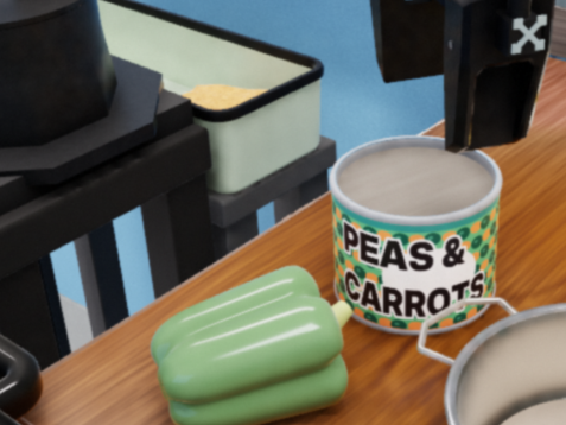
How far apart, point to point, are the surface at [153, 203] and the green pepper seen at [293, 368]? Around 27.9 centimetres.
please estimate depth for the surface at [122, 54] Around 76.7 centimetres.
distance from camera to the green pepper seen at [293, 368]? Around 32.0 centimetres.
